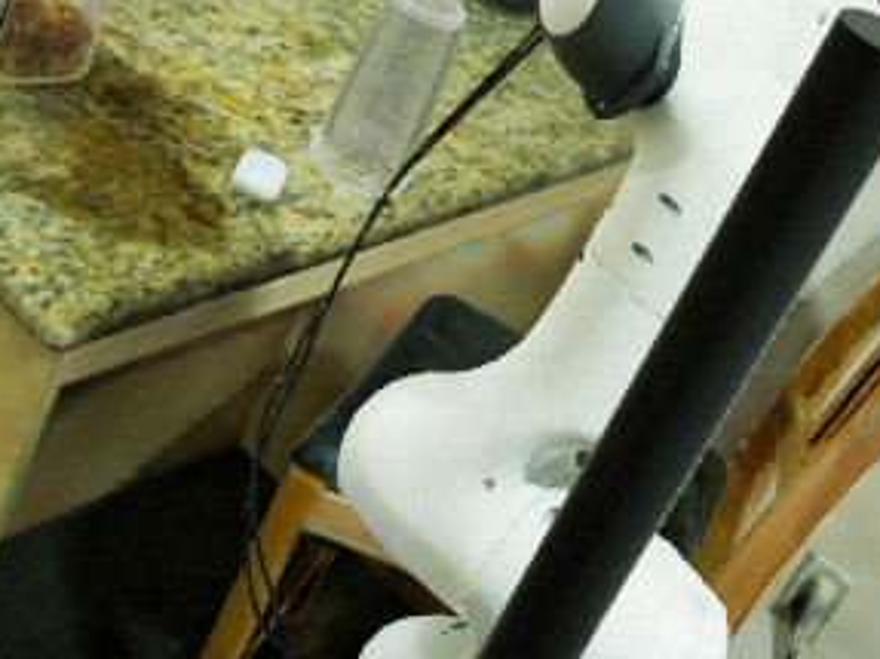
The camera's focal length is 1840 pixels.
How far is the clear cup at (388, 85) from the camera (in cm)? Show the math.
Real size ≈ 8.8 cm
Edge pixels: (352, 64), (435, 112)
Apparent size = √((435 - 352)² + (112 - 64)²) = 96 px
Distance = focal length · real size / apparent size = 1840 · 8.8 / 96 = 168.7 cm
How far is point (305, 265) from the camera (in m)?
1.62
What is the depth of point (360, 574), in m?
2.77
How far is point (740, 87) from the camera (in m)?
0.96
